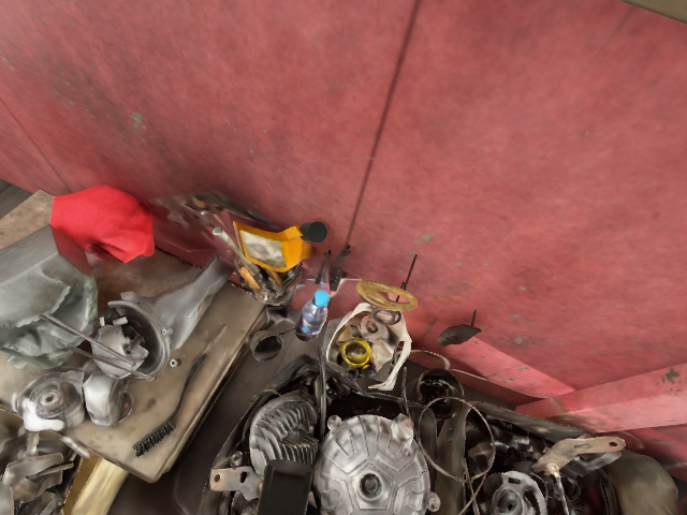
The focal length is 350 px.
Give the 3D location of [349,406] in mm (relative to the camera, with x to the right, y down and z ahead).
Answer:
(11, 274, 653)

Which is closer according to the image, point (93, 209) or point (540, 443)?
point (93, 209)

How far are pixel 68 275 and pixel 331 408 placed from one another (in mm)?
475

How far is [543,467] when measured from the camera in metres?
0.59

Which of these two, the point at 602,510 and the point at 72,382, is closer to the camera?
the point at 72,382

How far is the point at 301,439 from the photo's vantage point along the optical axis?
1.899 feet

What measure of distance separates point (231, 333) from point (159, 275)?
0.18 m

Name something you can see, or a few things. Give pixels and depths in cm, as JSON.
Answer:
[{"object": "clear plastic water bottle", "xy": [308, 321], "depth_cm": 63.4}, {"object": "red cloth", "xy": [122, 231], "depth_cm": 63.3}, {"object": "orange container", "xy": [284, 254], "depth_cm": 54.7}, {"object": "crumpled grey-green casing", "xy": [32, 293], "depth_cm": 49.7}, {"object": "small metal housing", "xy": [114, 406], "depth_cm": 54.9}]

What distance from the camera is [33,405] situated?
523 millimetres

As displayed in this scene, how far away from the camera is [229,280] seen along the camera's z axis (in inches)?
32.44

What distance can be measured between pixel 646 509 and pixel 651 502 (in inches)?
0.55

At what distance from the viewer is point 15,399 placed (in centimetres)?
54.4

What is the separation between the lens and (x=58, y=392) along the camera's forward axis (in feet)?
1.75

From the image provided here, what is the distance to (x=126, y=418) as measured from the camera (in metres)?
0.55

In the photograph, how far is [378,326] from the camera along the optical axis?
67.5cm

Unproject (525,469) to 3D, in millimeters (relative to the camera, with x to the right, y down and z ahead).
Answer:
(307, 357, 597)

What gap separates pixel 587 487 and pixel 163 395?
803 mm

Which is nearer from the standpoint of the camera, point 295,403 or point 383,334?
point 295,403
